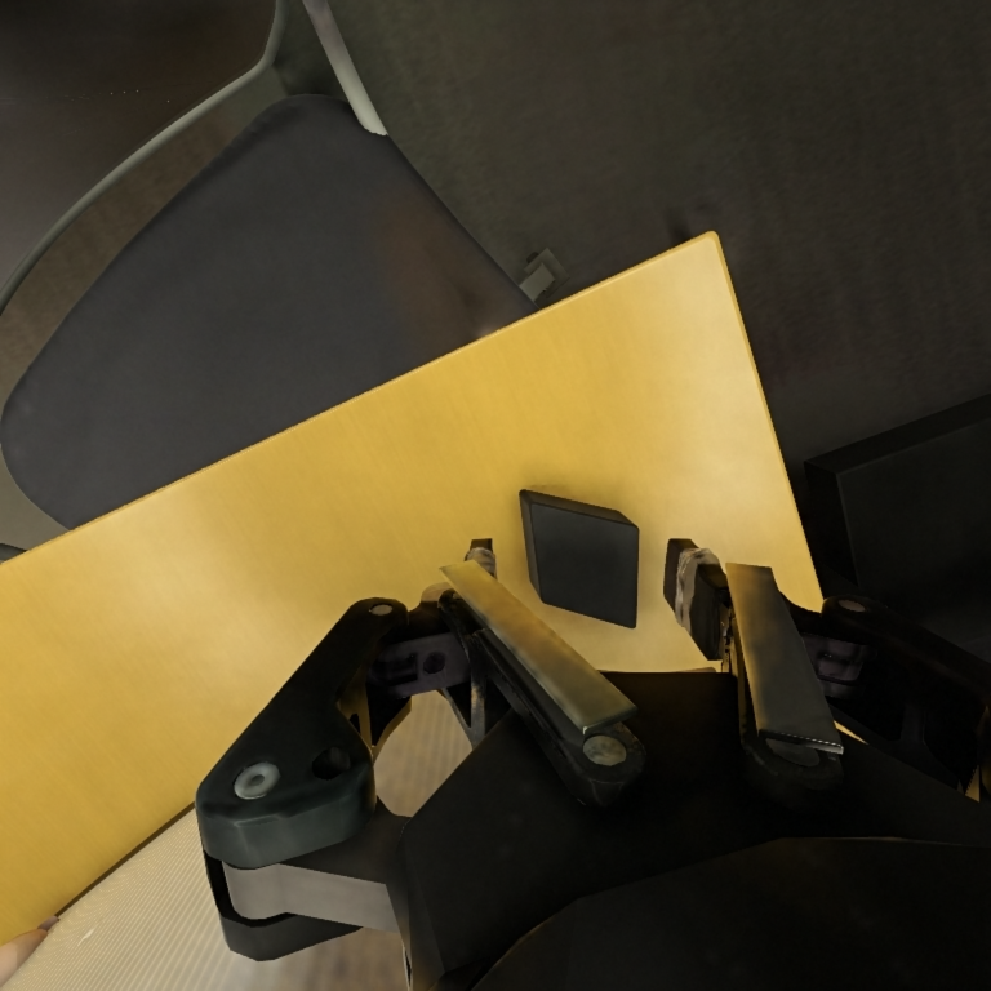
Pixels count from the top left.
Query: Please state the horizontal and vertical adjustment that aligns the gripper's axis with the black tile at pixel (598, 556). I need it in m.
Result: right 0.014; down 0.012
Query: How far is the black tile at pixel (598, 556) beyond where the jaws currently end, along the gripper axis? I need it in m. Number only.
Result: 0.032
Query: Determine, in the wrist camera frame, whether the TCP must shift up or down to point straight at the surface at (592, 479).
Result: up
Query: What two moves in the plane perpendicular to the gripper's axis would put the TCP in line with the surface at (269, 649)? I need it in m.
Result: left 0.134; down 0.067
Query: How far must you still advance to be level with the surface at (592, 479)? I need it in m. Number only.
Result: 0.050
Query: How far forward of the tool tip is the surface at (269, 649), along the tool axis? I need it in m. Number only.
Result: 0.049
